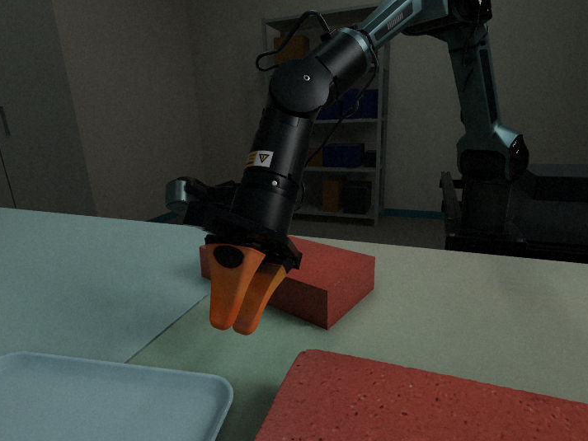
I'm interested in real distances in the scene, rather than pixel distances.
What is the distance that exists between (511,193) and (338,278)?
0.905 metres

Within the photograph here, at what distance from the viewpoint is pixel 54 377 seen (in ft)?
1.087

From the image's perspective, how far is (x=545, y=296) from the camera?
0.445 m

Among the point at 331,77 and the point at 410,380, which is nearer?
the point at 410,380

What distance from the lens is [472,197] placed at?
0.591 m

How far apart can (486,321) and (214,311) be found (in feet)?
1.030

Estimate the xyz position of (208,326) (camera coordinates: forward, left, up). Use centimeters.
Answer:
(40.9, 10.3, -12.8)

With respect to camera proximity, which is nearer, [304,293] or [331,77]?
[331,77]

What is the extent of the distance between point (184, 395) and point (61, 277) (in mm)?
379

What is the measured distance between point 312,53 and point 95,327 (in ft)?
1.328

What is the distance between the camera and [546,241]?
660mm

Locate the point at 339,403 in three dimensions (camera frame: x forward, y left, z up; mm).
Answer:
(232, -31, -125)

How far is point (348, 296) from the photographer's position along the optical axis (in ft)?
1.380

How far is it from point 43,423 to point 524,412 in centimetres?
36.3

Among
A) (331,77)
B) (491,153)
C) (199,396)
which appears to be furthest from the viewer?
(491,153)

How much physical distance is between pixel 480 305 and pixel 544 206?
64.7 centimetres

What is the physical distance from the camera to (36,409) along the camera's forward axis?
0.968 ft

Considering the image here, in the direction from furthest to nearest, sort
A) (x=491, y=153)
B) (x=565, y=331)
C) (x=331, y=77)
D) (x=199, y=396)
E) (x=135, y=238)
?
(x=135, y=238) → (x=491, y=153) → (x=565, y=331) → (x=331, y=77) → (x=199, y=396)

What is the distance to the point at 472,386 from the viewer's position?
243 millimetres

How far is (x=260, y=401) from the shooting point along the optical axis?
0.982 ft

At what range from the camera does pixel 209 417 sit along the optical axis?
282 mm

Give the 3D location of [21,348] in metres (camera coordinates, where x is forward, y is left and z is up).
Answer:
(0.381, 0.304, -0.143)

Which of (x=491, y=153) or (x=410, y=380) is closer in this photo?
(x=410, y=380)
